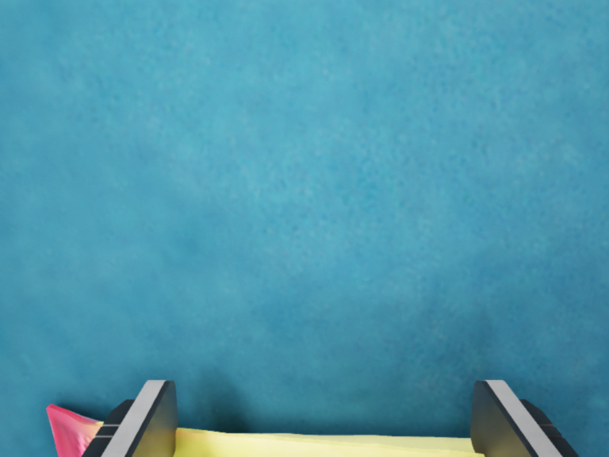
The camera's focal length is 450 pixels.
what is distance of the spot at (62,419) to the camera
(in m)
0.143
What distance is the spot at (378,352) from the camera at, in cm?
14.9
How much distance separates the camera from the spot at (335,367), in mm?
150
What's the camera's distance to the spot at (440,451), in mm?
122
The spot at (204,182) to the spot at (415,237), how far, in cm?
6.7
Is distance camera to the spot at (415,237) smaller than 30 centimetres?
yes
